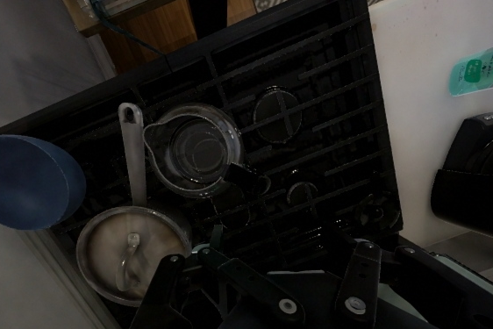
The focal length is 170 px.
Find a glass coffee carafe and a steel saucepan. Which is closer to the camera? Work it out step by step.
Glass coffee carafe: pixel (202, 157), depth ≈ 35.8 cm
Steel saucepan: pixel (133, 131), depth ≈ 24.1 cm
Comparison: 24.1 < 35.8
Answer: steel saucepan
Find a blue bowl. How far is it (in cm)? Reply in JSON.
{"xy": [8, 174], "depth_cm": 33.2}
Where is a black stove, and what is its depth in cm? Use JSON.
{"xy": [65, 112], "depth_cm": 32.9}
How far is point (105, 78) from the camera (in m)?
1.004
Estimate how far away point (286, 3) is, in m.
0.311
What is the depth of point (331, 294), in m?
0.076
